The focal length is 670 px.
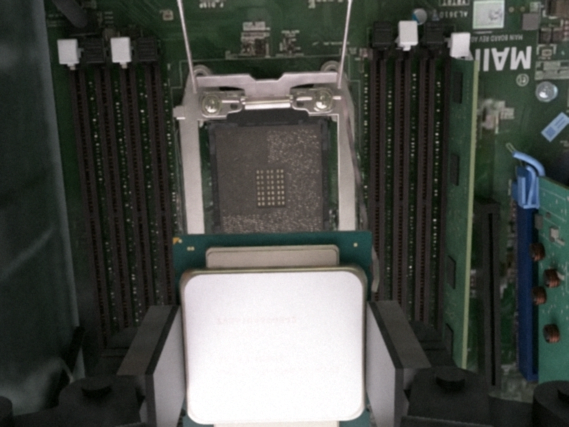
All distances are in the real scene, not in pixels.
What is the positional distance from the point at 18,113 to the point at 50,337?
0.095 meters

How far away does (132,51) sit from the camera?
276 millimetres

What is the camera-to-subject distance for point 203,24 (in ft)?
0.918

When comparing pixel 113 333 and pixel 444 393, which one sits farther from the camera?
pixel 113 333

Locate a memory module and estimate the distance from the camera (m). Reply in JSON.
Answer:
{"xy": [457, 301], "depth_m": 0.287}

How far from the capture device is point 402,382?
0.119 meters

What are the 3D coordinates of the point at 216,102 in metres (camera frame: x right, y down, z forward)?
(-0.028, -0.046, 0.282)

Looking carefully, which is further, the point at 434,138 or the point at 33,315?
the point at 434,138

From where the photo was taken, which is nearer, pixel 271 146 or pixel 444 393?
pixel 444 393

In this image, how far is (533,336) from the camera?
12.18 inches

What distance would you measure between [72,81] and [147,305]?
10.2cm

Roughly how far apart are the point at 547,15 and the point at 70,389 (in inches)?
9.98

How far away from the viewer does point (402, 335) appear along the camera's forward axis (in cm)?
13.3

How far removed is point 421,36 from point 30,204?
17.3cm

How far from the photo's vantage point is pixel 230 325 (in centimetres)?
15.3

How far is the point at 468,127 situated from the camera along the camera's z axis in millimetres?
264

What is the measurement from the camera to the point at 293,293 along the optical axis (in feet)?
0.496

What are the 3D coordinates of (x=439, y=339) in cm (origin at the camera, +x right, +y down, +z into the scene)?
(3.2, 2.6, 14.0)
